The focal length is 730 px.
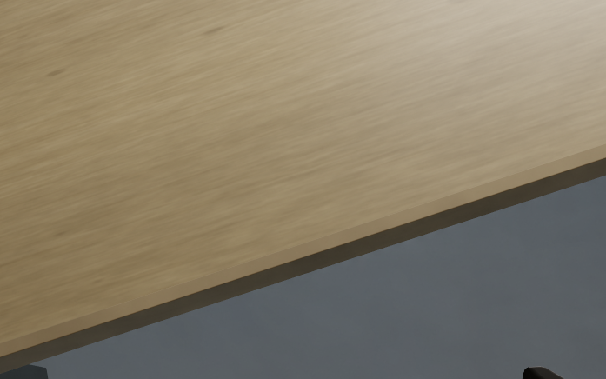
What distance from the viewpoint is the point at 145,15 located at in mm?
314

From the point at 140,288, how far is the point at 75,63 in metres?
0.106

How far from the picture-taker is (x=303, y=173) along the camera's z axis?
28.2 cm

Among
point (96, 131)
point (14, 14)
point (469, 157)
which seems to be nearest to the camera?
point (469, 157)

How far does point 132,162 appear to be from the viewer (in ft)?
0.960

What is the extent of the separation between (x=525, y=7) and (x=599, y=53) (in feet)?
0.110

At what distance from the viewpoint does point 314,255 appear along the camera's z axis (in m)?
0.274

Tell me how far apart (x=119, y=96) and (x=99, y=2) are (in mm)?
49

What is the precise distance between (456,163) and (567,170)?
0.128 feet

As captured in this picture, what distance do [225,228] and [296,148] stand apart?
4.2cm

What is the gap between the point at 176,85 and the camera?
0.989 ft

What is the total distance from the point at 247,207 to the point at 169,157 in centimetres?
3.9

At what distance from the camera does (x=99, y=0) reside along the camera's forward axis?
1.050 ft

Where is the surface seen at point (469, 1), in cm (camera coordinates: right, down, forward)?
(6.7, -7.6, 29.7)

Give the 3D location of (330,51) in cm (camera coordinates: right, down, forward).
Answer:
(1.1, -5.6, 29.7)

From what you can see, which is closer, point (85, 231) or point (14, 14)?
point (85, 231)

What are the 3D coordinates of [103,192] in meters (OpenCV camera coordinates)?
(-0.080, 0.001, 0.290)

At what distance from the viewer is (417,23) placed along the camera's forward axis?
0.973ft

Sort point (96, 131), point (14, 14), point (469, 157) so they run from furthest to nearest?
point (14, 14) > point (96, 131) > point (469, 157)

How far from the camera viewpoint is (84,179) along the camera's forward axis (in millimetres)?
293

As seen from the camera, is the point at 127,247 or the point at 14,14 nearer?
the point at 127,247

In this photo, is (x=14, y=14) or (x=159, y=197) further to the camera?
(x=14, y=14)

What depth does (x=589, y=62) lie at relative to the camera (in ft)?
0.926
